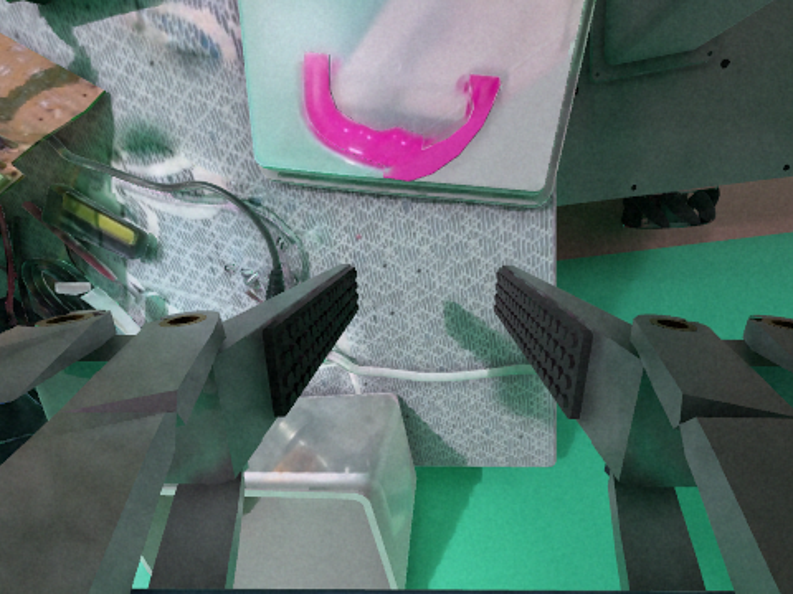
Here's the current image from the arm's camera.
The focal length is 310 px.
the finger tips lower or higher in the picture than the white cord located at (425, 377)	Higher
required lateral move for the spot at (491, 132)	Right
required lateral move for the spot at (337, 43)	Left
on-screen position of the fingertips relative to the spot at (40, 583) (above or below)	Above
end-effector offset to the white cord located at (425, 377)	0.1 centimetres to the left, then 8.2 centimetres down, then 6.6 centimetres forward
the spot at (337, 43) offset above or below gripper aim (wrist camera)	11.0 centimetres up
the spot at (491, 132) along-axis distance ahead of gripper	3.6 centimetres
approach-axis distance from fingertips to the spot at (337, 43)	4.3 centimetres
